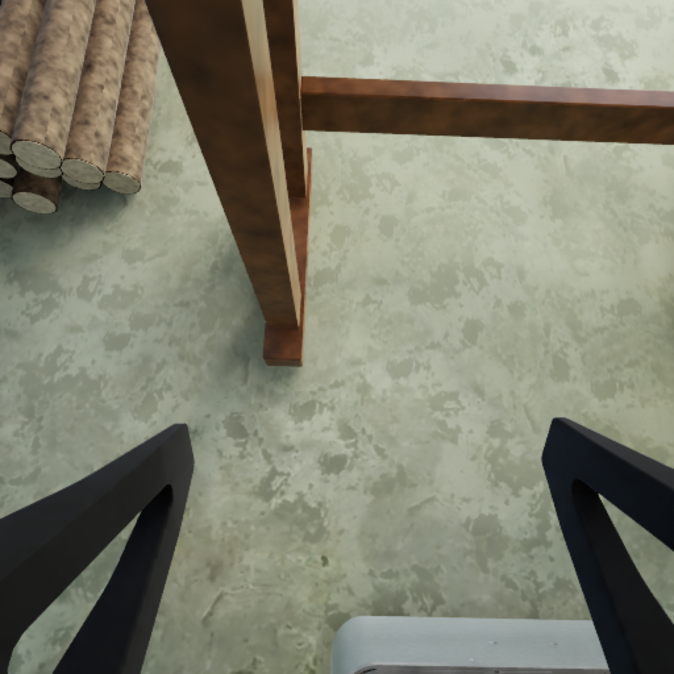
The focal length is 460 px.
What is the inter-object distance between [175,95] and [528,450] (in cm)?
107.5

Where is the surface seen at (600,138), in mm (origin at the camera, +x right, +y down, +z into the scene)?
(441, -331, 763)

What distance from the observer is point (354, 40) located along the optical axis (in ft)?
3.67

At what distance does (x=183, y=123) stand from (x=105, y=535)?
1129 mm

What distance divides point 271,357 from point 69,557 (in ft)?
2.48

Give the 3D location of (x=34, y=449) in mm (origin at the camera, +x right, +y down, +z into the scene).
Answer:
(-538, 200, 814)

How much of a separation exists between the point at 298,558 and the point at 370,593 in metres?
0.13

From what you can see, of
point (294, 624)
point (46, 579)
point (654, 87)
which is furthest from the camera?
point (654, 87)

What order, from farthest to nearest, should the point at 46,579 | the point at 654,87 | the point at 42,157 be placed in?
the point at 654,87 → the point at 42,157 → the point at 46,579

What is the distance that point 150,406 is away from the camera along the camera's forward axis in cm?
84.2

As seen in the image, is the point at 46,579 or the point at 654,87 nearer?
the point at 46,579

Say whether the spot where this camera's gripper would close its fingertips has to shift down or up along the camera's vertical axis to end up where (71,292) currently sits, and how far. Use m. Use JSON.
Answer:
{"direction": "up", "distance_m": 0.113}

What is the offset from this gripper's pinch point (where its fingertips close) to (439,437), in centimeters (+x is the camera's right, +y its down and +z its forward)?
(17.9, 15.9, 72.3)

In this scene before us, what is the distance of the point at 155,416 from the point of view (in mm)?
836

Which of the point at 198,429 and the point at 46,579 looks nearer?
the point at 46,579

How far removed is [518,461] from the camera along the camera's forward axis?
829mm

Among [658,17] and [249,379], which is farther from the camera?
[658,17]

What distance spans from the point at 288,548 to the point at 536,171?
3.044ft

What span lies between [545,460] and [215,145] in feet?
1.16

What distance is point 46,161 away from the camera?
807mm

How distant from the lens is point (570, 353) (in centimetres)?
89.2

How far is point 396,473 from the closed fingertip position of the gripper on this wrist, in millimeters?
742

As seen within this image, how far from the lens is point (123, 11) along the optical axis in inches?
37.83

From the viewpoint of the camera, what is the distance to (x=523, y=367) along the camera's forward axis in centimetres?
88.1

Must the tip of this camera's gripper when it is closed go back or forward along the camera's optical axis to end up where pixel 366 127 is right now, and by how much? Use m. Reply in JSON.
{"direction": "forward", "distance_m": 0.637}

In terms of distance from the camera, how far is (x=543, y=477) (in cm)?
82.1

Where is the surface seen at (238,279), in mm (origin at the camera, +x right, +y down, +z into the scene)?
(-198, -115, 921)
